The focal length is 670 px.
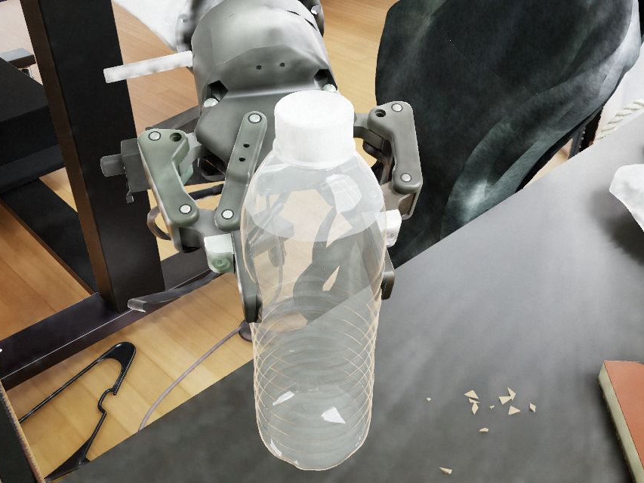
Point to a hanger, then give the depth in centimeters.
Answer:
(127,354), 109.4 centimeters

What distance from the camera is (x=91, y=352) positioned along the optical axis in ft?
3.622

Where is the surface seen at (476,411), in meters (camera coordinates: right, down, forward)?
(0.102, 0.113, 0.445)

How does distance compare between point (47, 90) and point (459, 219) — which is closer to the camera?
point (459, 219)

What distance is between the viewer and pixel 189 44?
0.388 metres

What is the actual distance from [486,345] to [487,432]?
0.078m

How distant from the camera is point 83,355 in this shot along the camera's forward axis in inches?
43.26

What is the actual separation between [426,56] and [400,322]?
357mm

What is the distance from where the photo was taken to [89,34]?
0.805m

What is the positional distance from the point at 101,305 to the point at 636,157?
78.8 cm

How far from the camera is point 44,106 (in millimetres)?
1371

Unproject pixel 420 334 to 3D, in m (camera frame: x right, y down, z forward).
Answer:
(0.073, 0.070, 0.502)

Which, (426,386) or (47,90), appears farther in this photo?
(47,90)

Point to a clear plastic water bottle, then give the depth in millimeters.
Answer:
(318, 324), 279 millimeters

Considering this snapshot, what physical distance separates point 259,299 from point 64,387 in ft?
2.842

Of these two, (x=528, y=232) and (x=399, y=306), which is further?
(x=528, y=232)

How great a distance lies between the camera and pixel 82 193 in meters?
0.921

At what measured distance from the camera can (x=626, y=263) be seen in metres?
0.568

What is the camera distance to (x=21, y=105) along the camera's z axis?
1374 millimetres
